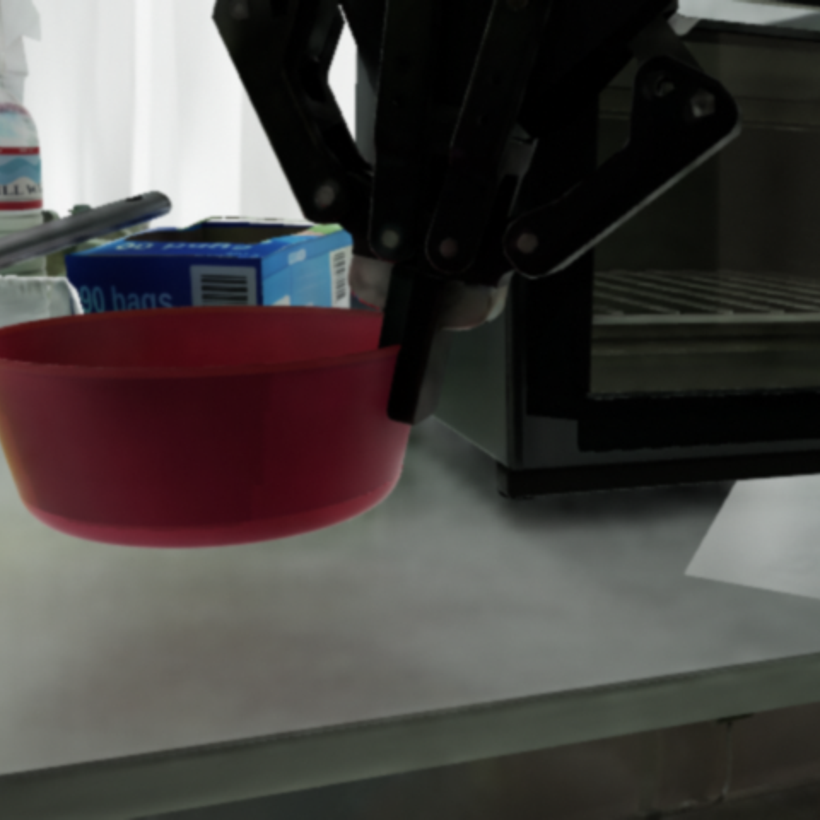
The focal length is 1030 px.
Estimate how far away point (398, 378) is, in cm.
25.2
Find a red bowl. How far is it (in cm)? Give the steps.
Location: (149, 395)
Opposite edges: (0, 440), (387, 414)
Size in the image = √((387 − 0)² + (440 − 414)²) = 388 px
Physical size ≈ 9.1 cm
Distance from the camera = focal length × physical size ÷ size in the image = 1030 × 9.1 ÷ 388 = 24.2 cm
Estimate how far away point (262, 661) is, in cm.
27.5
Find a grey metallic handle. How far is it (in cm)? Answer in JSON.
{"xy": [128, 212], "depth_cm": 61.1}
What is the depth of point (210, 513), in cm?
23.5
